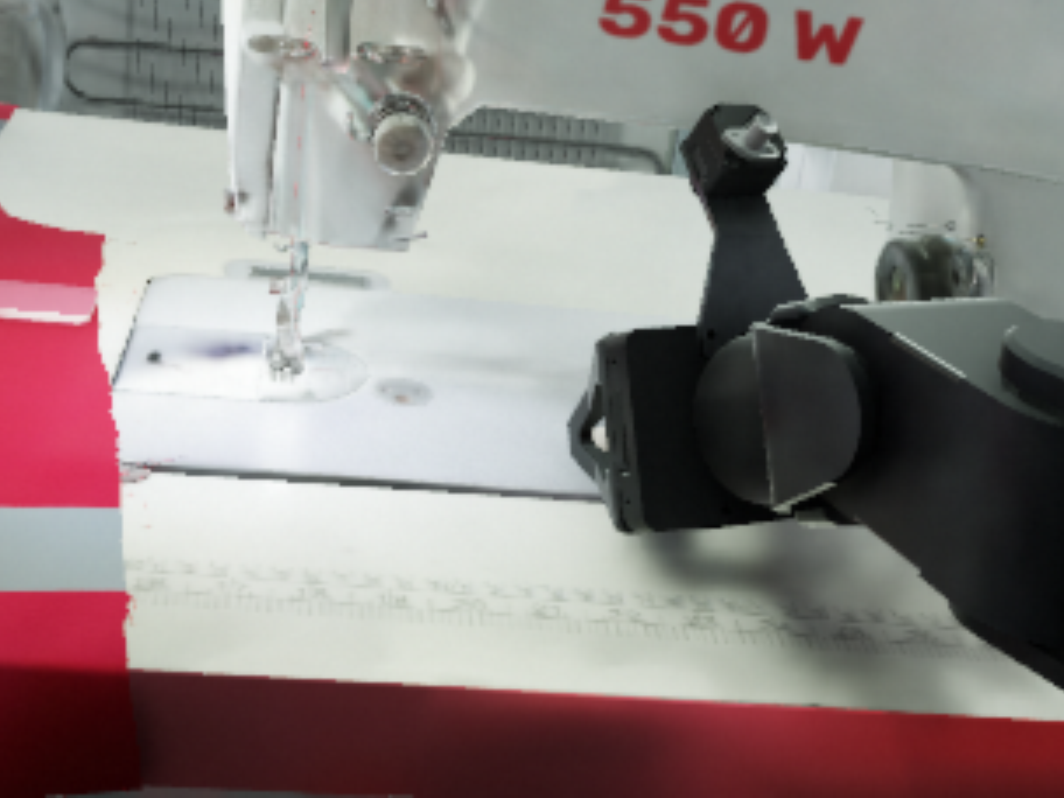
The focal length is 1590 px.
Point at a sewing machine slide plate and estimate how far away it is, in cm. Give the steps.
Location: (173, 362)
Edge pixels: (123, 356), (258, 368)
Size in the image = sqrt((258 - 123)**2 + (368 - 356)**2) = 136 px
True size ~ 5.4 cm
Depth = focal length * true size / size in the image = 1590 * 5.4 / 136 = 63.1 cm
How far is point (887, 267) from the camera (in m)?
0.615
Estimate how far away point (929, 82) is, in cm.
58.3
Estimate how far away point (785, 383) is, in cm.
45.6
